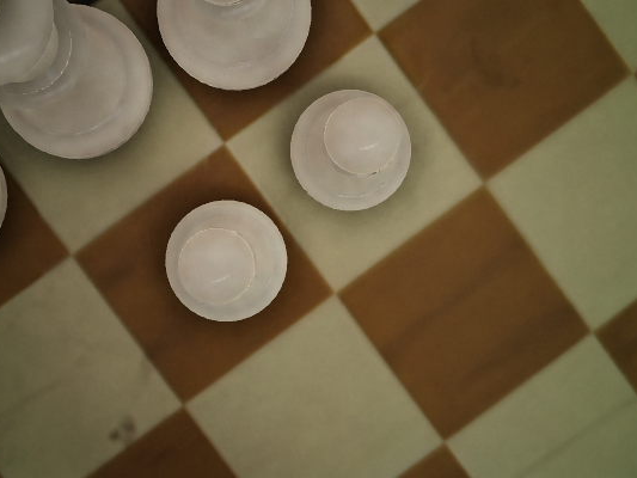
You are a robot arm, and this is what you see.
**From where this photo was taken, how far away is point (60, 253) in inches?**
Roughly 4 inches.

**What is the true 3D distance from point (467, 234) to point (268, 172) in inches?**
They're about 1 inch apart.

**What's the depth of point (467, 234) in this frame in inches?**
Close to 4 inches.

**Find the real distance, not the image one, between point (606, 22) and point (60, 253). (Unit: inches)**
That's roughly 3 inches.

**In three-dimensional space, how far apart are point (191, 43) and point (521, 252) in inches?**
~2 inches

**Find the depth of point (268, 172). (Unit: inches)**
4 inches from the camera.

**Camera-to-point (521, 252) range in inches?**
Depth: 5 inches.

